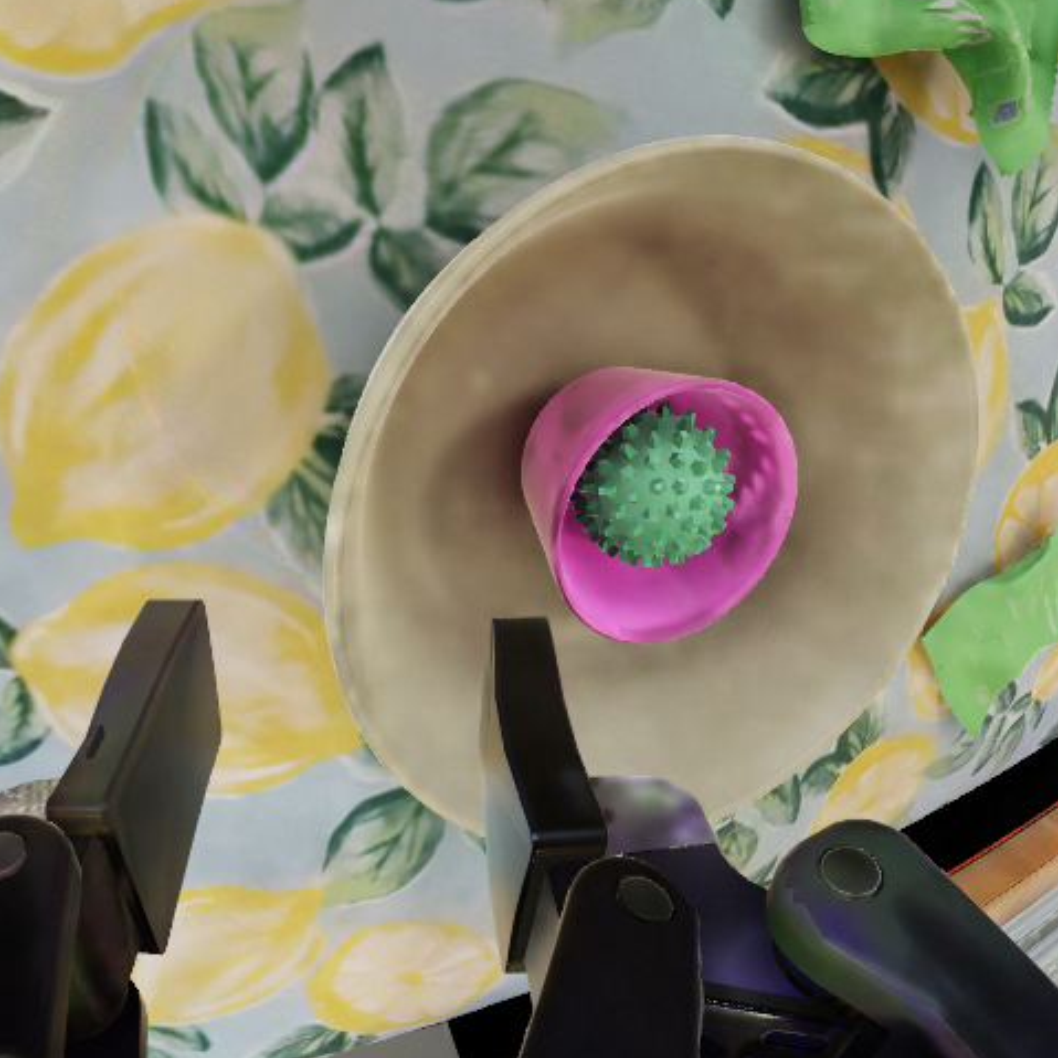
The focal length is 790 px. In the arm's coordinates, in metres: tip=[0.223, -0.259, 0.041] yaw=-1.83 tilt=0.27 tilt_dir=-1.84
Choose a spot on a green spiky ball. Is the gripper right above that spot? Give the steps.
Green spiky ball: pixel (628, 498)
Going straight down, the gripper lands at: (275, 464)
Offset right in the picture ≈ 0.065 m
Offset up in the picture ≈ 0.001 m
Picture right, in the arm's axes = (cos(yaw), sin(yaw)) = (cos(-1.83), sin(-1.83)) = (-0.256, -0.967)
Picture up, in the arm's axes = (-sin(yaw), cos(yaw)) = (0.967, -0.256)
Move = offset right · picture right + offset up · picture up = 0.065 · (-0.256, -0.967) + 0.001 · (0.967, -0.256) = (-0.016, -0.063) m
Goal = tip + move = (0.223, -0.259) + (-0.016, -0.063) = (0.207, -0.322) m
Distance to move = √((-0.016)² + (-0.063)²) = 0.065 m
Lined up (within 0.02 m)? 0.065 ≥ 0.02, so no
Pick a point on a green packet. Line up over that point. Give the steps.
Green packet: pixel (990, 610)
Going straight down, the gripper lands at: (275, 464)
Offset right in the picture ≈ 0.267 m
Offset up in the picture ≈ -0.072 m
Picture right, in the arm's axes = (cos(yaw), sin(yaw)) = (cos(-1.83), sin(-1.83)) = (-0.256, -0.967)
Picture up, in the arm's axes = (-sin(yaw), cos(yaw)) = (0.967, -0.256)
Move = offset right · picture right + offset up · picture up = 0.267 · (-0.256, -0.967) + (-0.072) · (0.967, -0.256) = (-0.138, -0.240) m
Goal = tip + move = (0.223, -0.259) + (-0.138, -0.240) = (0.085, -0.499) m
Distance to move = √((-0.138)² + (-0.240)²) = 0.277 m
Lined up before the move (within 0.02 m)? 0.277 ≥ 0.02, so no
